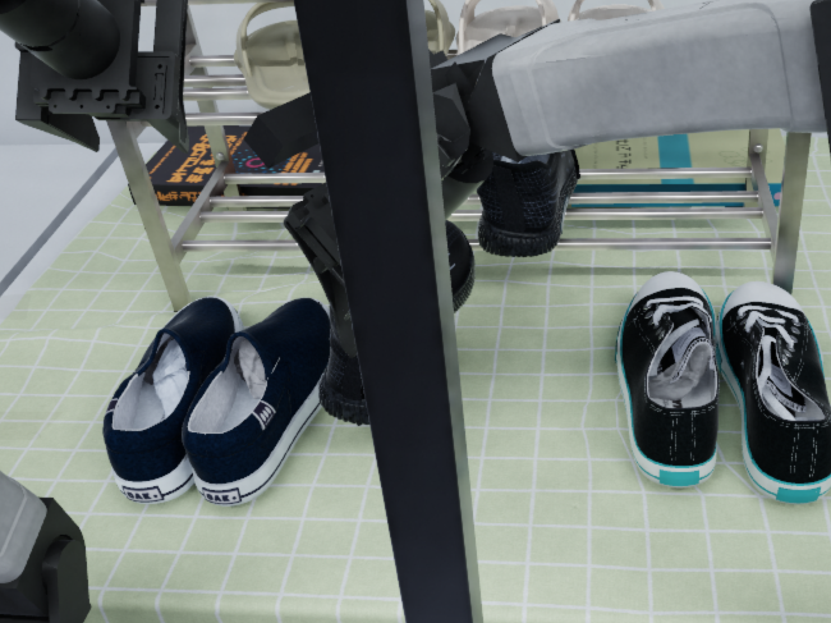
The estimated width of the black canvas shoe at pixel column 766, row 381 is 7.6 cm.
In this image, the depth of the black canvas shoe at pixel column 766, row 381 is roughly 82.0 cm.
